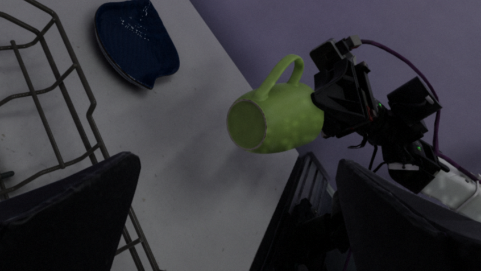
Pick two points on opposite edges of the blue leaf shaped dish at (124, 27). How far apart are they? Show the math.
Physical size: about 15.4 cm
Edge pixels: (114, 2), (155, 81)
Apparent size = sqrt((155 - 114)^2 + (81 - 2)^2) = 89 px
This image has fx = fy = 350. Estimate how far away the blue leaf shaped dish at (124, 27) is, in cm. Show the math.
Depth = focal length * physical size / apparent size = 350 * 15.4 / 89 = 60.6 cm
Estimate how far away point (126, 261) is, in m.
0.398
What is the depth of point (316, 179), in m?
0.905
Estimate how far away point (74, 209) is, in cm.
10.0
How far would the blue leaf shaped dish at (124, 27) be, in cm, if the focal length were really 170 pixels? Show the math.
Depth = focal length * physical size / apparent size = 170 * 15.4 / 89 = 29.4 cm
